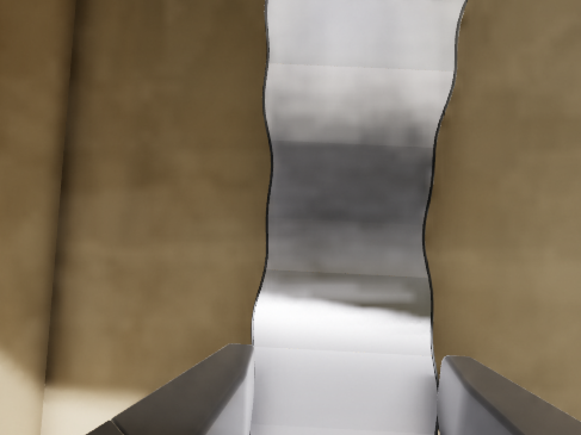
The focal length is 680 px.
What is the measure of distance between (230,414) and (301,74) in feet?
0.18

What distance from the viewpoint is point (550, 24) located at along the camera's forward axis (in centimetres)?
15.9

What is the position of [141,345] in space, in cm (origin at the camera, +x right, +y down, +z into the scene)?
(-3.8, 3.3, 17.4)

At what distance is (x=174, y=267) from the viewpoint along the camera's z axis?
6.84 inches

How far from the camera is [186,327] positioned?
17.2 centimetres

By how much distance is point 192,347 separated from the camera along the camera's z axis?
6.72 inches

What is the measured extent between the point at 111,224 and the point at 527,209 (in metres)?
0.10

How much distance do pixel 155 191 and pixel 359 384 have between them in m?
0.09

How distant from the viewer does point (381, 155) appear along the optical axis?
117mm

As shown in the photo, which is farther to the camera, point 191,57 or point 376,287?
point 191,57

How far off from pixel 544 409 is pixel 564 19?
109 millimetres

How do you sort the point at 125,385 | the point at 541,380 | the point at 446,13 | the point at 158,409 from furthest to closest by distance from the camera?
the point at 125,385 > the point at 541,380 > the point at 446,13 > the point at 158,409

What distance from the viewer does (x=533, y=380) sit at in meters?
0.15

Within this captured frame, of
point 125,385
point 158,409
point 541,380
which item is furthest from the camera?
point 125,385

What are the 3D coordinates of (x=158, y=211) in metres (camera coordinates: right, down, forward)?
(-0.034, -0.002, 0.176)

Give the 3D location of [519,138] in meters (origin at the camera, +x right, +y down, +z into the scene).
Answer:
(0.054, -0.018, 0.158)

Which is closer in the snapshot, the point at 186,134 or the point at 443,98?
the point at 443,98

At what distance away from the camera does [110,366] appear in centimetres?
17.5

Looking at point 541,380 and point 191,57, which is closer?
point 541,380

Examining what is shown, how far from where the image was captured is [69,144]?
0.18 m

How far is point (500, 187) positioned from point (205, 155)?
73 mm

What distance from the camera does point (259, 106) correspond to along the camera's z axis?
17.3 centimetres

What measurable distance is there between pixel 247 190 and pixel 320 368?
0.230 feet
